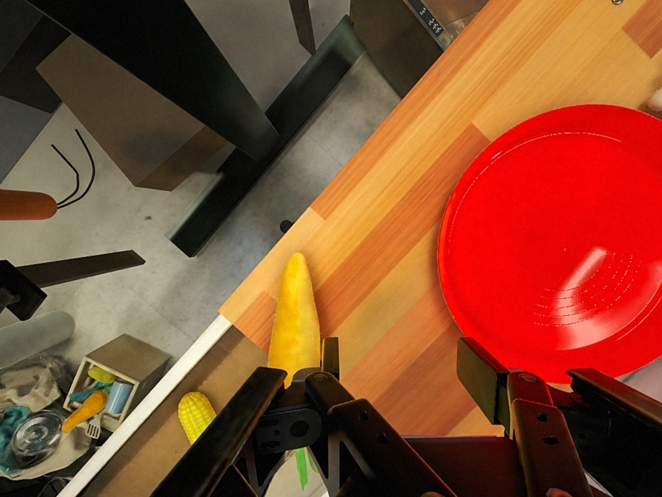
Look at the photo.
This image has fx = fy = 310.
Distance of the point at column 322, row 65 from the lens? 0.719 metres.
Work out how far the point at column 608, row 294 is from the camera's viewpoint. 0.222 metres.
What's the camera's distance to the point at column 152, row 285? 0.816 metres.
